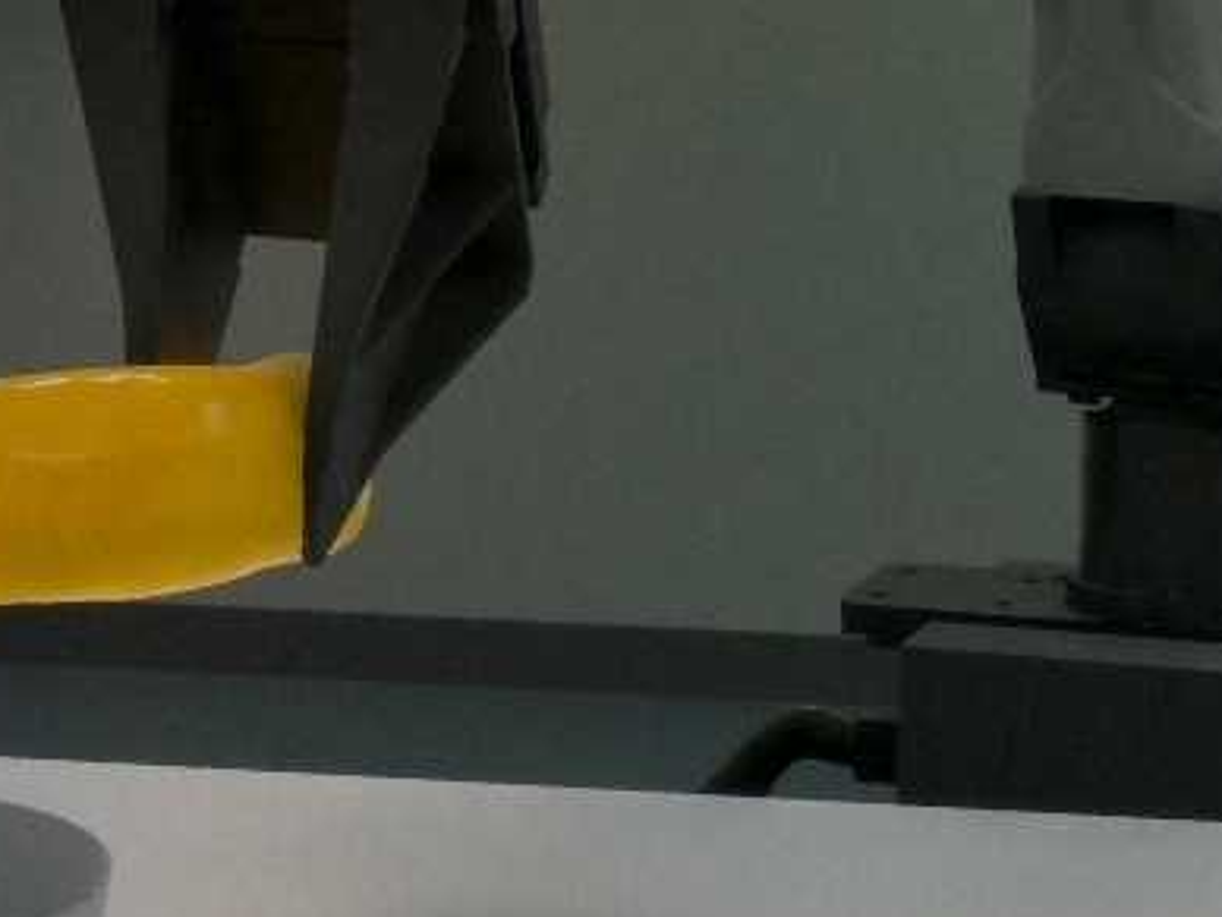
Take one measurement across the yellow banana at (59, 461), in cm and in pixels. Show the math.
Real size ≈ 3.7 cm
Opposite edges: (52, 372), (70, 601)
Size in pixels = √((70 - 52)² + (601 - 372)²) = 230 px
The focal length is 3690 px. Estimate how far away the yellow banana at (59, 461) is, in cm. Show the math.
Distance = focal length × real size / size in pixels = 3690 × 3.7 / 230 = 59.4 cm
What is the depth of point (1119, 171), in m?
1.048
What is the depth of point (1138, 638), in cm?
109.8
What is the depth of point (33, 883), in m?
0.687
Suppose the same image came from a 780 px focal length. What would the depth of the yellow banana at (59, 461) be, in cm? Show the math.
Distance = focal length × real size / size in pixels = 780 × 3.7 / 230 = 12.5 cm
